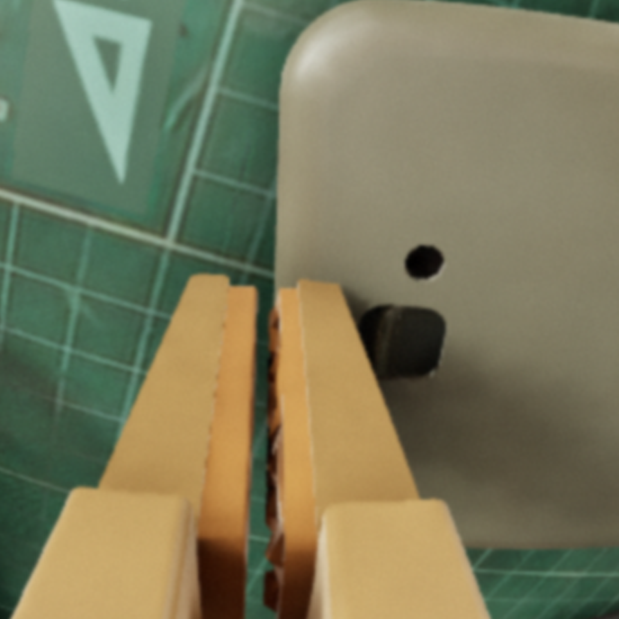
Query: Tell me the distance from the viewpoint to the surface at (x=84, y=532). [cm]
Result: 2.9 cm
Query: The surface at (x=91, y=377) vs the surface at (x=174, y=413), which is nearer the lens?
Result: the surface at (x=174, y=413)
Query: Say the depth of the surface at (x=381, y=552). [cm]
Result: 3.0 cm
